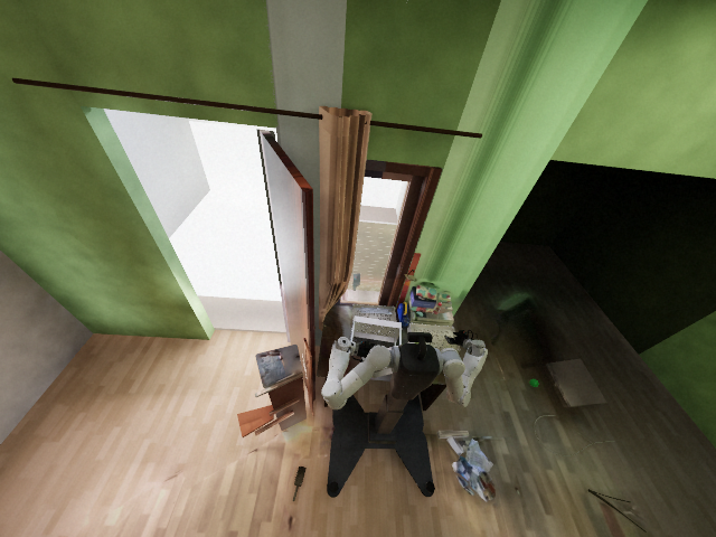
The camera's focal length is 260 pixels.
The extra depth of the white shelf seen at (393, 337) over the furniture seen at (282, 364) is forty-two centimetres.
The extra depth of the crumpled paper seen at (474, 464) over the beige curtain seen at (339, 233) is fifty-four centimetres.
The extra depth of the surface at (388, 445) over the surface at (426, 83) is ninety-five centimetres.
The extra depth of the surface at (407, 451) over the surface at (339, 367) is sixty-eight centimetres.
The distance of the beige curtain seen at (339, 233) from the white shelf seen at (393, 337) is about ninety-eight centimetres.
From where the picture was taken, the surface at (591, 134) is about one hundred twenty-seven centimetres away.
The distance of the crumpled paper seen at (474, 464) from the furniture seen at (282, 364) is about one hundred seventy-two centimetres.
